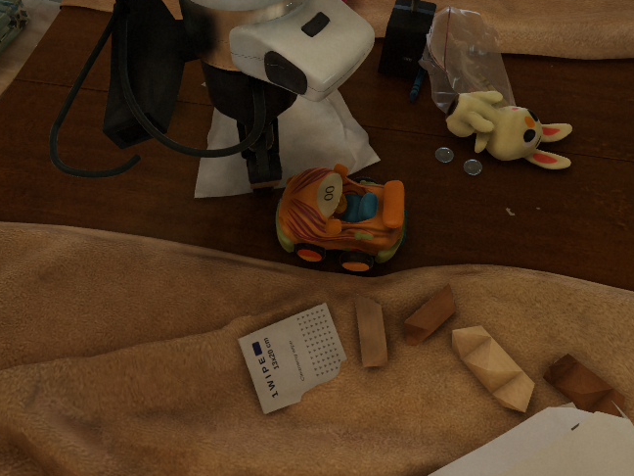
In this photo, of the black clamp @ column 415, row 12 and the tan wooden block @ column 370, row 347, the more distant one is the black clamp.
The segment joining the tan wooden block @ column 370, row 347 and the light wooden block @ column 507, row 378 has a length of 11 centimetres.
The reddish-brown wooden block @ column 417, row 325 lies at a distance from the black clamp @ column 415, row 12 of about 35 centimetres.
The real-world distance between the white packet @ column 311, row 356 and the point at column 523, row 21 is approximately 49 centimetres.
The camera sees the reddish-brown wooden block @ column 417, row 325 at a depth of 40 centimetres.
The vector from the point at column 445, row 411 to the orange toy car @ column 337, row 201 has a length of 19 centimetres.
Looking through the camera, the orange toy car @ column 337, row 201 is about 40 centimetres away.
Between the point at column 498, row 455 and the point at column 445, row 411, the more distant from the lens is the point at column 445, row 411.
